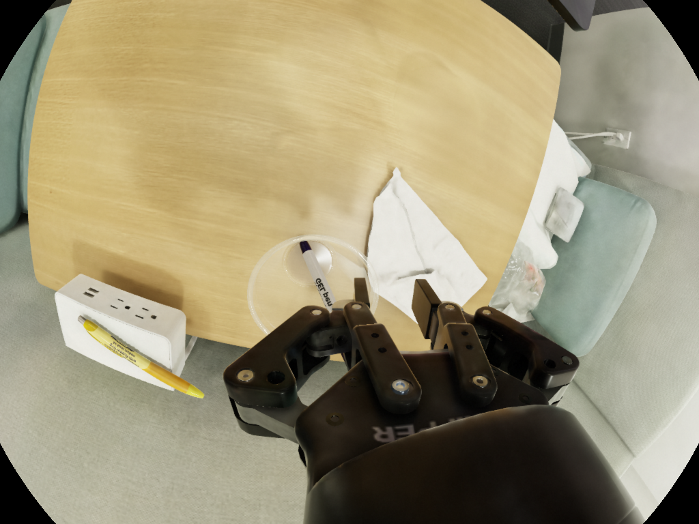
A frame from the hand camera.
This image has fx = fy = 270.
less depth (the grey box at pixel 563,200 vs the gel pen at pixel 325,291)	The gel pen
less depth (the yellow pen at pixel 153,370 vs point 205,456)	The yellow pen at pixel 153,370
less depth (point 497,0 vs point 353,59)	Point 353,59
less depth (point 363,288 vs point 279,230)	Point 363,288
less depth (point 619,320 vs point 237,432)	Point 237,432
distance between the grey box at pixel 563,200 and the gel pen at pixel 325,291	28.4 inches
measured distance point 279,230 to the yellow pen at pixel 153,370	6.9 inches
